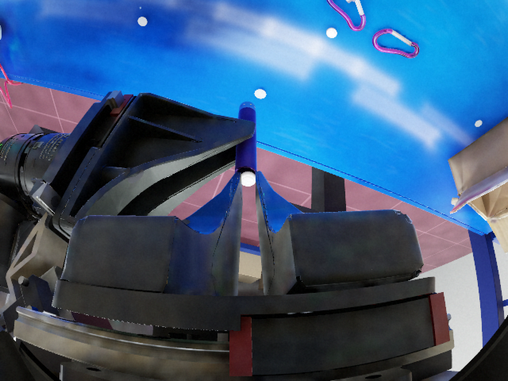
The distance separating the red charging cable from the fingertips is 16.5 inches.
Relative to the gripper, the purple carabiner clip located at <375, 43> is on the right.
